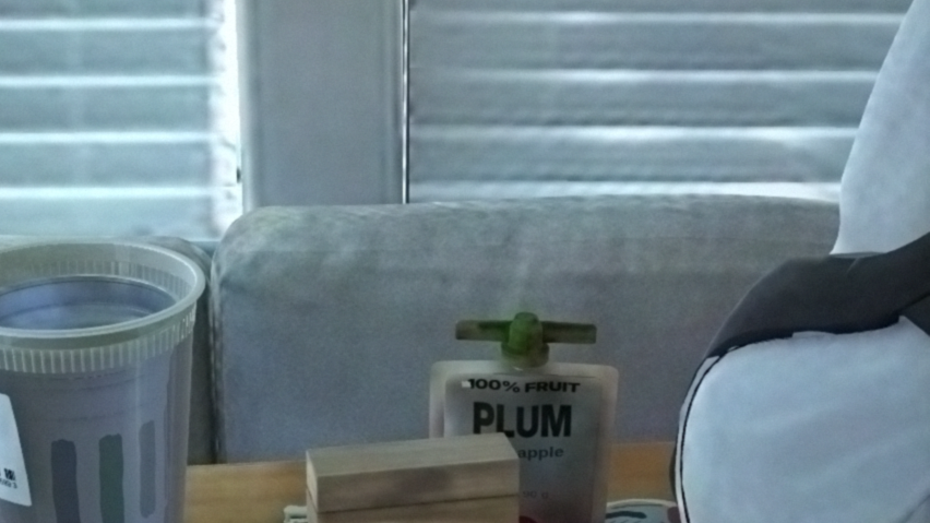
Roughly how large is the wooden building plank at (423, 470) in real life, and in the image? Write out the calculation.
Real span ≈ 7.8 cm
Endpoints: (306, 481), (519, 462)
Span in the image = sqrt((519 - 306)^2 + (481 - 462)^2) = 214 px
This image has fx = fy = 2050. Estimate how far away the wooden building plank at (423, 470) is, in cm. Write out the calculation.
Depth = focal length * real span / span in the image = 2050 * 7.8 / 214 = 74.7 cm
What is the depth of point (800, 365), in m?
0.41
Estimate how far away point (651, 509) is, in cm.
97.8
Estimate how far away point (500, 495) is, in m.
0.75
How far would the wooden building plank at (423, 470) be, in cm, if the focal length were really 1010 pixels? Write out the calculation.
Depth = focal length * real span / span in the image = 1010 * 7.8 / 214 = 36.8 cm
